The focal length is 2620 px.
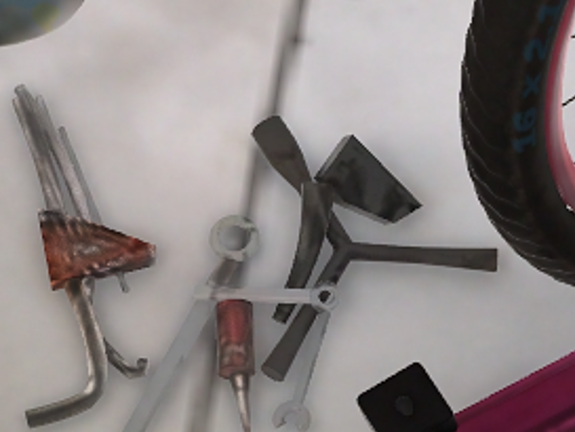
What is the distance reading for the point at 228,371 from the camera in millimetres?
1615

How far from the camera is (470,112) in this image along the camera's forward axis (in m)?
1.43

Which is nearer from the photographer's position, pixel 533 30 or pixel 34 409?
pixel 533 30

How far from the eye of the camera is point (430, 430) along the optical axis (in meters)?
1.43

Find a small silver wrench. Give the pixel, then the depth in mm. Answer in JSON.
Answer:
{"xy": [279, 416], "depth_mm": 1609}

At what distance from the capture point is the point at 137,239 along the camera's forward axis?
5.426 feet

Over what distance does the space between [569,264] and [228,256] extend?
241 mm

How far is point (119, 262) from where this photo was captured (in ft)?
5.40

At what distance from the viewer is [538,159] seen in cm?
145.2

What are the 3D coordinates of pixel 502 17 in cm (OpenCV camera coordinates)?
(11.4, -10.5, 139.2)

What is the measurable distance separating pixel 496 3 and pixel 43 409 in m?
0.41

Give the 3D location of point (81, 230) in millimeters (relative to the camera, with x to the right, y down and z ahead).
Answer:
(-131, 9, 1656)

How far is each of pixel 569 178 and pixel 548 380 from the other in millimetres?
136

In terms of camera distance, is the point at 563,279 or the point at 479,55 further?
the point at 563,279

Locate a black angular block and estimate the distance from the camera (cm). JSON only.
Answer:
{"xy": [367, 188], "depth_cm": 165.3}

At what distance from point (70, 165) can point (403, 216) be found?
217 mm

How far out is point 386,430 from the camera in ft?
4.70

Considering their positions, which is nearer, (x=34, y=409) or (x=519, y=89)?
(x=519, y=89)

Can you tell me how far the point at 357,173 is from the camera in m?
1.65
